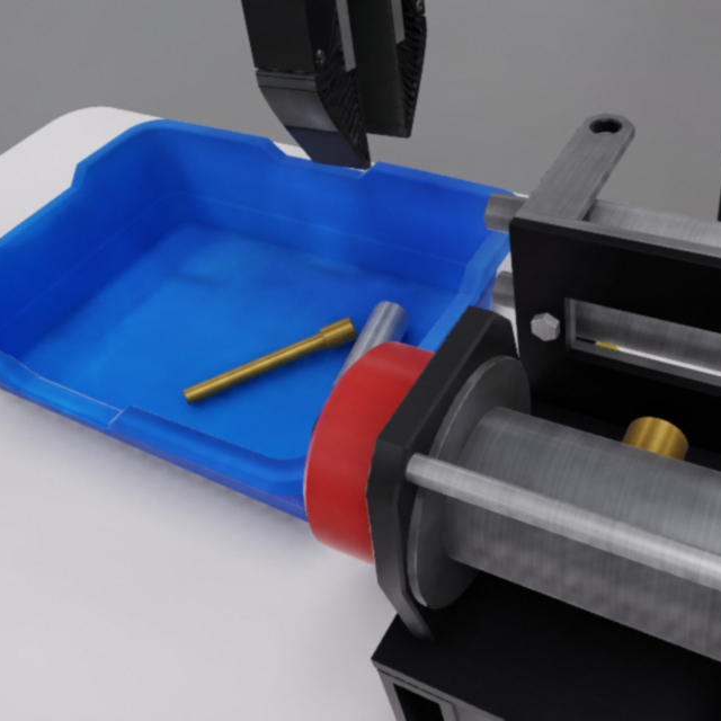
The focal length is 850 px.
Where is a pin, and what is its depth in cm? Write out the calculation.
Location: (329, 338)
Opposite edges: (186, 398), (353, 327)
Size in the image = sqrt((353 - 186)^2 + (398 - 327)^2) = 181 px
Physical size: about 10.9 cm
Depth = focal length * physical size / size in the image = 850 * 10.9 / 181 = 51.2 cm
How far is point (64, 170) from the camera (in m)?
0.747
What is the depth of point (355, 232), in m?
0.578
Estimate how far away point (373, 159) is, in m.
2.124
